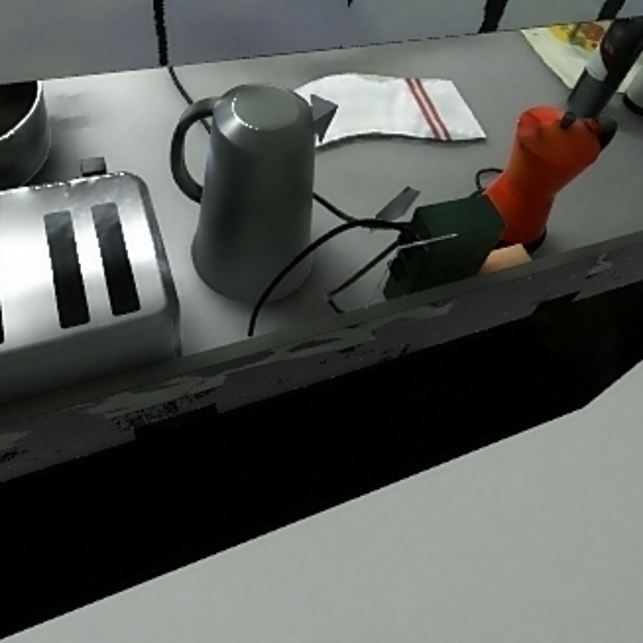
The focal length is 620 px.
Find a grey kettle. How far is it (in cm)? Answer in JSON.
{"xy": [236, 236], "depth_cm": 73.5}
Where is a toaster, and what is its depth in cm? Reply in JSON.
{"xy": [105, 301], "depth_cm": 59.6}
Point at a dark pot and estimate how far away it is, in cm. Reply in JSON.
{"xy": [34, 142], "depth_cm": 83.8}
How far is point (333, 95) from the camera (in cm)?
108.8
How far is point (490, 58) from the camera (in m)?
1.26
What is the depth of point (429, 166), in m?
1.04
